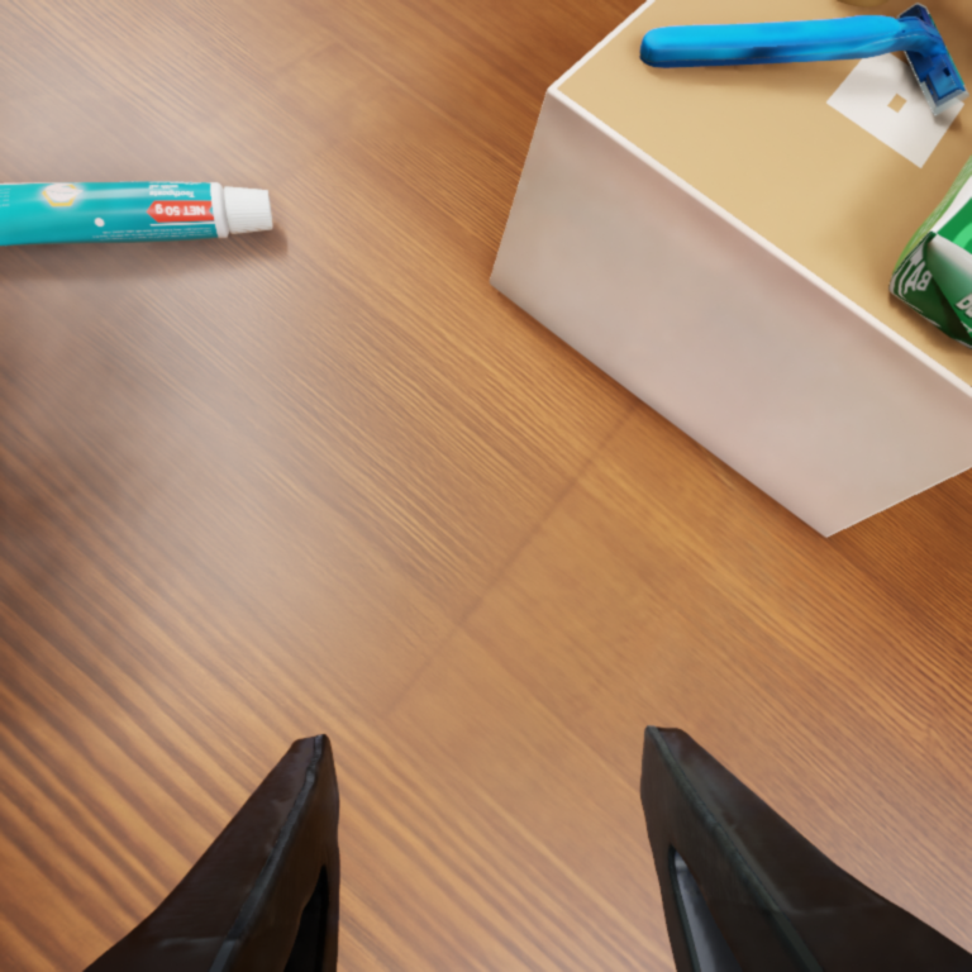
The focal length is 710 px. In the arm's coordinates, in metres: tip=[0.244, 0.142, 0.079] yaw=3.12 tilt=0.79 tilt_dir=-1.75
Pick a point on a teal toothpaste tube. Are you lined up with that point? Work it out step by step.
Teal toothpaste tube: pixel (82, 217)
Going straight down, the gripper lands at: (410, 759)
Gap right in the image ≈ -0.125 m
Gap up in the image ≈ 0.201 m
Image right, in the arm's axes = (cos(yaw), sin(yaw)) = (cos(3.12), sin(3.12)) = (-1.000, 0.022)
Image up, in the arm's axes = (-sin(yaw), cos(yaw)) = (-0.022, -1.000)
Move = gap right · image right + gap up · image up = -0.125 · (-1.000, 0.022) + 0.201 · (-0.022, -1.000) = (0.121, -0.204) m
New position = tip + move = (0.244, 0.142) + (0.121, -0.204) = (0.365, -0.062) m
Distance to move = √(0.121² + (-0.204)²) = 0.237 m
Lined up (within 0.02 m)? 0.237 ≥ 0.02, so no
